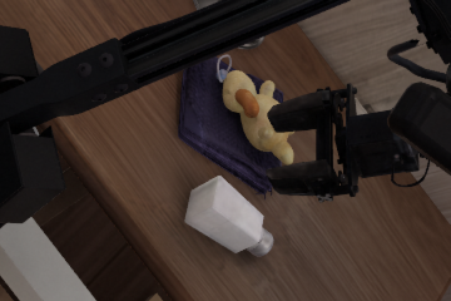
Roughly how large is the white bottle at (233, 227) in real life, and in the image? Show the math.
Actual span ≈ 7.8 cm
Edge pixels: (192, 189), (263, 255)
Apparent span = √((263 − 192)² + (255 − 189)²) = 97 px
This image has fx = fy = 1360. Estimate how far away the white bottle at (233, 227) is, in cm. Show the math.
Distance from the camera = focal length × actual span / apparent span = 1360 × 7.8 / 97 = 109.4 cm
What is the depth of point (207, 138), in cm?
111.2
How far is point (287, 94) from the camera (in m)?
1.225
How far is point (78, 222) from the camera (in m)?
1.954
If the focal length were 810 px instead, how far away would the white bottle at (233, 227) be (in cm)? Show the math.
Distance from the camera = focal length × actual span / apparent span = 810 × 7.8 / 97 = 65.1 cm
